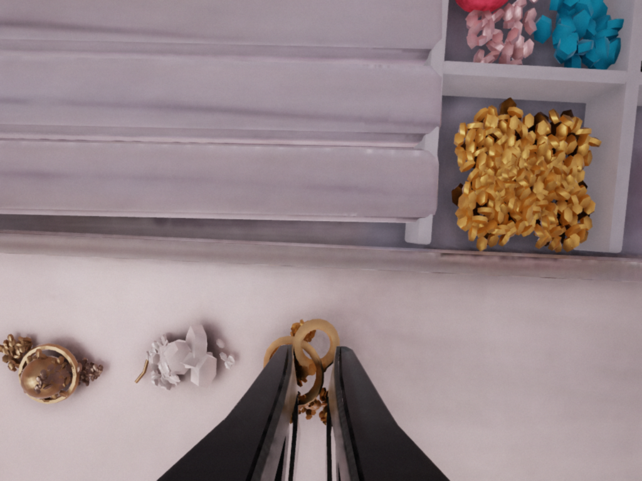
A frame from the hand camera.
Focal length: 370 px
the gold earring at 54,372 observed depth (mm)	114
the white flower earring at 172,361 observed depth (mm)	110
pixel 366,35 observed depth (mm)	96
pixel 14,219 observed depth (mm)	114
